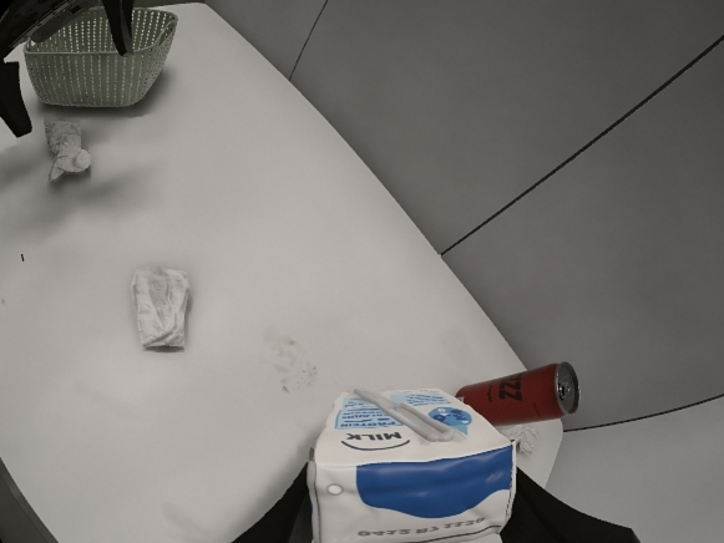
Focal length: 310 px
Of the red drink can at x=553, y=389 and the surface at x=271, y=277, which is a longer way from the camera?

the surface at x=271, y=277

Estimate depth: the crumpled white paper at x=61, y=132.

approximately 21 cm

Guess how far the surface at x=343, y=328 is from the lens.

approximately 32 cm

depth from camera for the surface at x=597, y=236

approximately 28 cm

